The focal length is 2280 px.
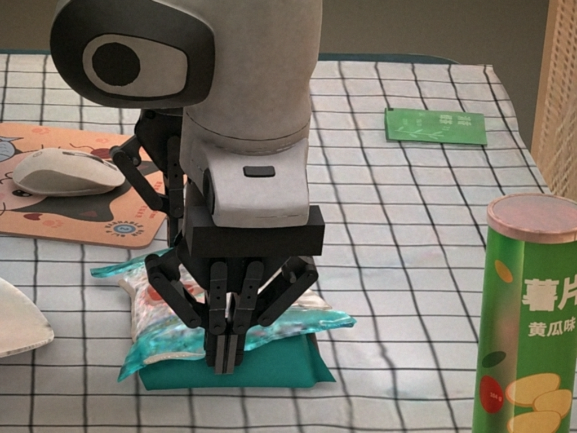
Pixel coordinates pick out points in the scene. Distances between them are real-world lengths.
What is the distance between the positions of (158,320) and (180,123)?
0.194 meters

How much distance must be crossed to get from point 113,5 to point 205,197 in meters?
0.148

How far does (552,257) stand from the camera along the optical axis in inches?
58.92

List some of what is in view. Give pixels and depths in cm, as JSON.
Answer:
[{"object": "white mouse", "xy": [105, 176], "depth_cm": 202.0}, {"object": "green flat packet", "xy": [444, 121], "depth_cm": 224.9}]

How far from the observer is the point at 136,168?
1.831 metres

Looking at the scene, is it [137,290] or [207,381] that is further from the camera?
[137,290]

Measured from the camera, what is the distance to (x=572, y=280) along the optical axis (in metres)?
1.511

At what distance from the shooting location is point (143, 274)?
1821 millimetres

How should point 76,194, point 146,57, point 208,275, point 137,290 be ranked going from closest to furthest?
point 146,57 → point 208,275 → point 137,290 → point 76,194

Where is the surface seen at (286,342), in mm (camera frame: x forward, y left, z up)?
(1689, 1, -93)

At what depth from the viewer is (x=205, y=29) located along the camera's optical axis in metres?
1.490

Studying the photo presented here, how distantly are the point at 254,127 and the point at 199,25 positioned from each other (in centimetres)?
8.4

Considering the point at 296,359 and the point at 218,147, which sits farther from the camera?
the point at 296,359

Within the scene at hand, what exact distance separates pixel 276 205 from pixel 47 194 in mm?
534

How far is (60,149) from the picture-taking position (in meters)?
2.035

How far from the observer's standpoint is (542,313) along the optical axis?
1512mm

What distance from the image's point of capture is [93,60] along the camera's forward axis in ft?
4.912

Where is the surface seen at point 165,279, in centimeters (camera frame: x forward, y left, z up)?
(162.0, 8.7, -4.5)
